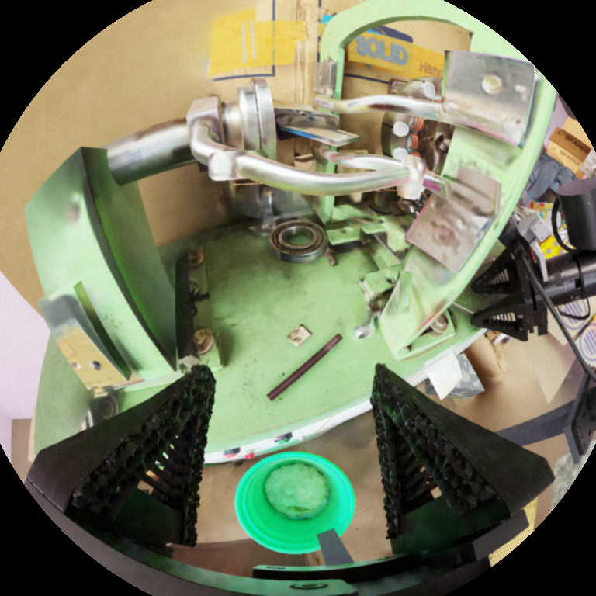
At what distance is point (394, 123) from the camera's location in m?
0.151

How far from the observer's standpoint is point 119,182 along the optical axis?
0.118 m

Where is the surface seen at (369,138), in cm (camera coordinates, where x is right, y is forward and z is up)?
(11.6, 29.9, 26.1)

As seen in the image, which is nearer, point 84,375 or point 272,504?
point 84,375

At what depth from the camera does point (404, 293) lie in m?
0.152

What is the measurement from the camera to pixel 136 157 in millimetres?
107

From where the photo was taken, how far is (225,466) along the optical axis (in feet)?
2.306

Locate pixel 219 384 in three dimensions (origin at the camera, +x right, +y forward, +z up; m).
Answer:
(-0.075, 0.199, -0.083)

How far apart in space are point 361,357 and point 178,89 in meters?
0.377

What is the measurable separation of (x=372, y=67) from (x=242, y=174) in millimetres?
345

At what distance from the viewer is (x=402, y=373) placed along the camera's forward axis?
0.206 meters

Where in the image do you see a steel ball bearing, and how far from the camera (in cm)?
[302,227], 31.6 cm

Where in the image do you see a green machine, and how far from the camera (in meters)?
(474,195), 0.086 meters

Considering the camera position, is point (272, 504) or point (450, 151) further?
point (272, 504)

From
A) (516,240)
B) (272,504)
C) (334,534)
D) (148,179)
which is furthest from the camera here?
(272,504)

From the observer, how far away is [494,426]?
2.395 ft

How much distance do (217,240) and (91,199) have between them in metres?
0.243

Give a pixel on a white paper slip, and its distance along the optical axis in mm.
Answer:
(451,372), 223 mm

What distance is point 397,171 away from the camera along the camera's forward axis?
0.231 feet

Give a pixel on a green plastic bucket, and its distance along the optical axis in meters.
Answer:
(277,536), 0.340 meters

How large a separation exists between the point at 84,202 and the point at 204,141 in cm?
7.9

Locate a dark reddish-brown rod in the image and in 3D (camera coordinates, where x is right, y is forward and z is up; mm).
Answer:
(333, 344), at (35, 219, -45)
